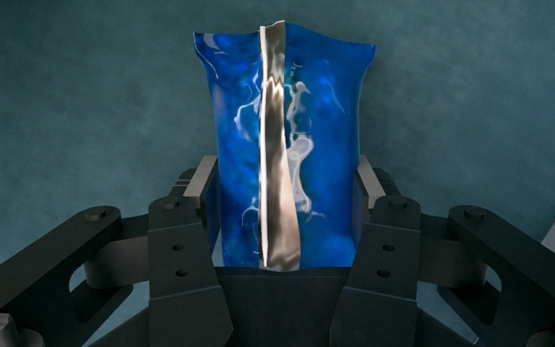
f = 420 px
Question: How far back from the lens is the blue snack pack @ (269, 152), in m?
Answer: approximately 0.127 metres

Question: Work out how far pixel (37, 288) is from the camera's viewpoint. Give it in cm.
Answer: approximately 8.6 centimetres

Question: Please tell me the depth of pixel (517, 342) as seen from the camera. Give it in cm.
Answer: approximately 9.0 centimetres

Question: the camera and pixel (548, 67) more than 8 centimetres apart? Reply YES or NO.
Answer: YES

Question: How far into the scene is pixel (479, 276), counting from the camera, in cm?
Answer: approximately 10.9 centimetres

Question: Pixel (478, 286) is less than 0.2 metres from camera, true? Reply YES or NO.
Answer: YES

